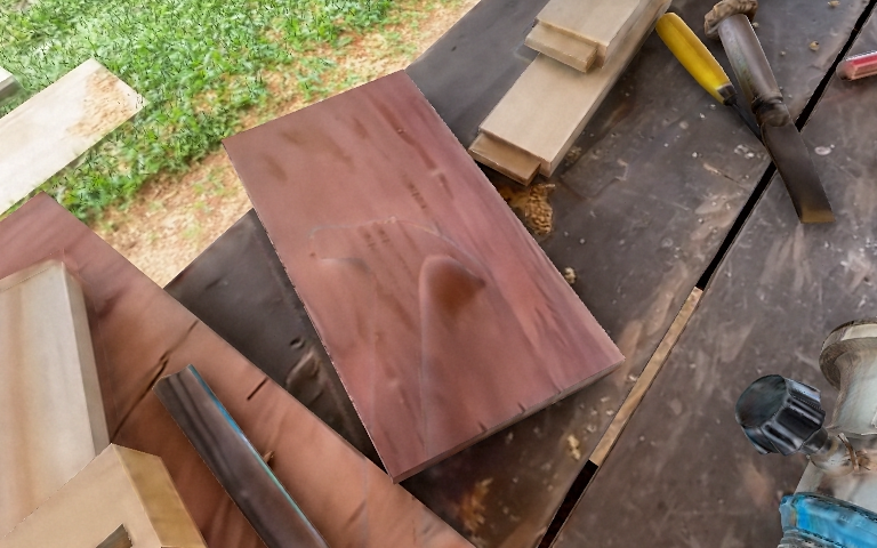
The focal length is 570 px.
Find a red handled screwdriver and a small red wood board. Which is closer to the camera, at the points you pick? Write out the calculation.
Red handled screwdriver: at (868, 62), depth: about 57.7 cm
Small red wood board: at (351, 182), depth: about 49.6 cm
Compare the depths: 49.6 < 57.7
Closer: small red wood board
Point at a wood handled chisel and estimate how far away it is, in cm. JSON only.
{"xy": [791, 159], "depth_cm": 52.4}
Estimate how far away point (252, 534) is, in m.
0.379
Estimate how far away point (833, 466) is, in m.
0.330
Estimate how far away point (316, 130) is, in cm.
52.4
